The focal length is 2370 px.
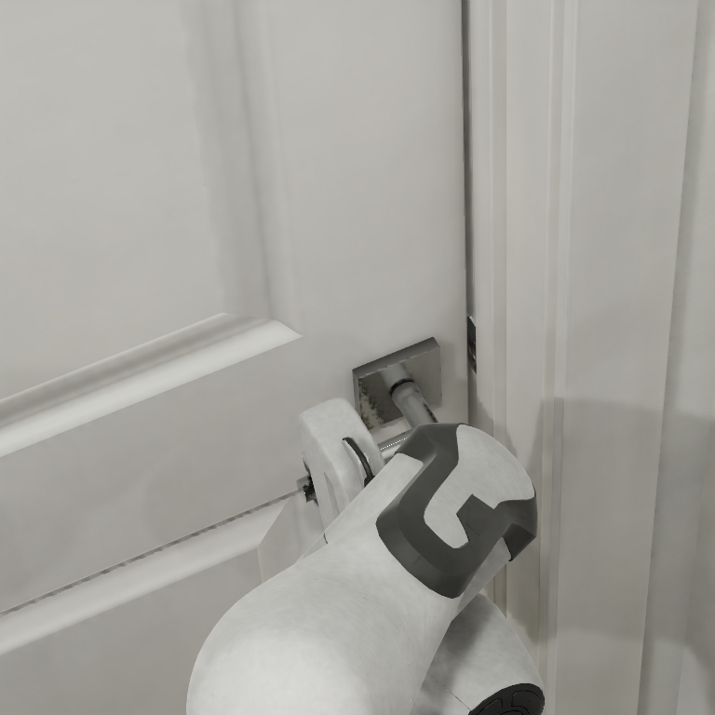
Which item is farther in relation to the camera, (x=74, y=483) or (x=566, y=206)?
(x=74, y=483)

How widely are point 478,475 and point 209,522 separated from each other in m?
0.407

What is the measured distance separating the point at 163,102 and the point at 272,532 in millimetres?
491

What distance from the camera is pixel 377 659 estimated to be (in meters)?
1.158

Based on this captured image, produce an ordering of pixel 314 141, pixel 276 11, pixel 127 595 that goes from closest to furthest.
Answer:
pixel 276 11 < pixel 314 141 < pixel 127 595

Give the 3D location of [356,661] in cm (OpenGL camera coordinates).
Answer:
(-0.1, -14.6, -113.5)

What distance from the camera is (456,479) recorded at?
138.0 centimetres

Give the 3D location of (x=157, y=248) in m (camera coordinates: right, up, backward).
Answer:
(-0.128, 0.070, -1.523)

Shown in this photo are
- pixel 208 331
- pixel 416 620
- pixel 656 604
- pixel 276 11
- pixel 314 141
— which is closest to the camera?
pixel 416 620

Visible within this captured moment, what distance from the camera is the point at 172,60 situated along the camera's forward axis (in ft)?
4.619

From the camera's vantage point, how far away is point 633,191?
1485mm

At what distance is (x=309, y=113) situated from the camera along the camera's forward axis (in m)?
1.492

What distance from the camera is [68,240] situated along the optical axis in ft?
4.857

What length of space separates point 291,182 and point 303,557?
0.805 feet

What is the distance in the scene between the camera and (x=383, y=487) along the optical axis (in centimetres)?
144.6

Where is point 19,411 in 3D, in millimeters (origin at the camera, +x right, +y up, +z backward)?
(-227, -36, -1589)

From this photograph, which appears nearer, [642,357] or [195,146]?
[195,146]

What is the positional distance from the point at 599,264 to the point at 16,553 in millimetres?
475

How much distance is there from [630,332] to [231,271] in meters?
0.272

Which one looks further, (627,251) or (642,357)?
(642,357)

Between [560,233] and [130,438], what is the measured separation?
0.351 m

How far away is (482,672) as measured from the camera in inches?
57.48

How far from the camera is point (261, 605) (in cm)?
116.9
